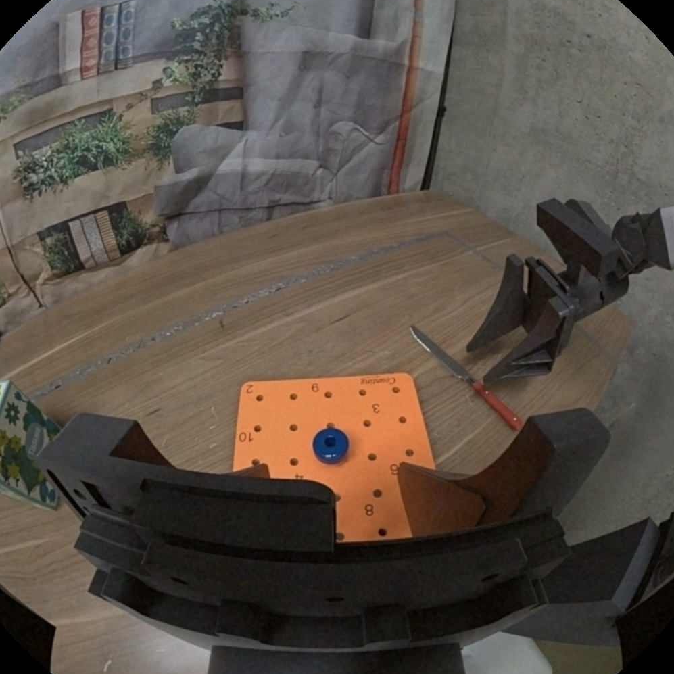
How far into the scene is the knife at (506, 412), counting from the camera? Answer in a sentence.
That's 12.7 inches.
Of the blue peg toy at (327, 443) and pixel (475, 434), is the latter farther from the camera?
Yes
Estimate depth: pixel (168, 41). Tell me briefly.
Approximately 11.2 inches.
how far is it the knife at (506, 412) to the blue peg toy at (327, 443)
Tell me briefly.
Somewhere around 8.7 inches.
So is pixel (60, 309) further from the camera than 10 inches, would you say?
Yes
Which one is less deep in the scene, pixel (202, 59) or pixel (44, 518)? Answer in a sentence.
The closer one is pixel (44, 518).
